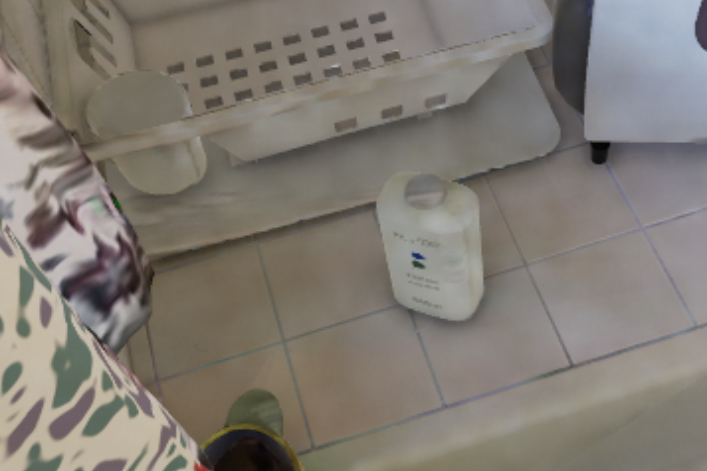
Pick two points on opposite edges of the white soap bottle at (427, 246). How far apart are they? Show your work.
Physical size ≈ 7.8 cm
Opposite edges: (384, 249), (481, 243)
Size in the image = √((481 - 384)² + (249 - 243)²) = 97 px
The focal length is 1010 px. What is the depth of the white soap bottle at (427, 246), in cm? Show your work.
Distance = focal length · physical size / size in the image = 1010 · 7.8 / 97 = 81.2 cm
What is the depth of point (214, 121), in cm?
85.1
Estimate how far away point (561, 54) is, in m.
0.877
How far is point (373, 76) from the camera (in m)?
0.864
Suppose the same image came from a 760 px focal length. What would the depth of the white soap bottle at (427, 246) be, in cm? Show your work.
Distance = focal length · physical size / size in the image = 760 · 7.8 / 97 = 61.1 cm
